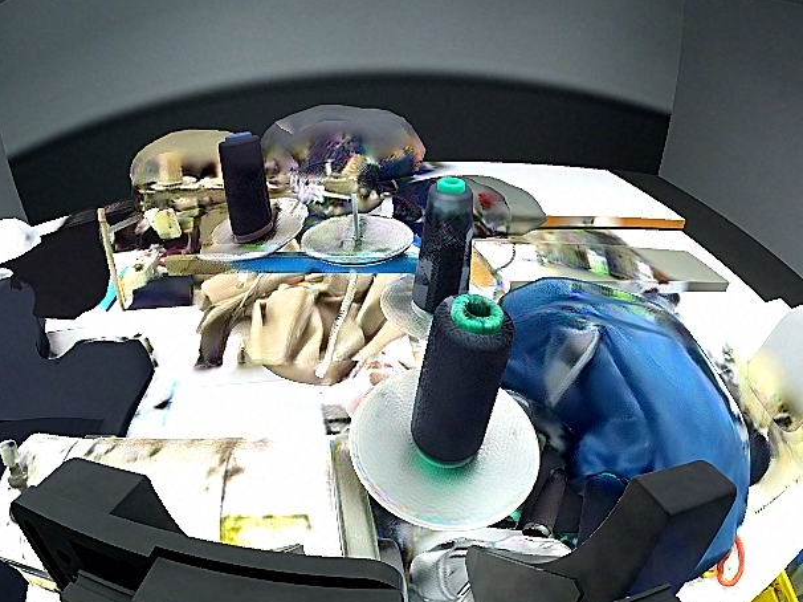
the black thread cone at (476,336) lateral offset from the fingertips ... right: 39 millimeters
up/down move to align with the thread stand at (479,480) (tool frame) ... down: 15 millimeters
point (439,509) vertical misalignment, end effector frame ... down: 21 millimeters
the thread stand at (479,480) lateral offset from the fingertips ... right: 56 millimeters
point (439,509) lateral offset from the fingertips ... right: 30 millimeters
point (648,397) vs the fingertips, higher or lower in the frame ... higher
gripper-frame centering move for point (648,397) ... right: 310 millimeters and down: 46 millimeters
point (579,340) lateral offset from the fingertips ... right: 240 millimeters
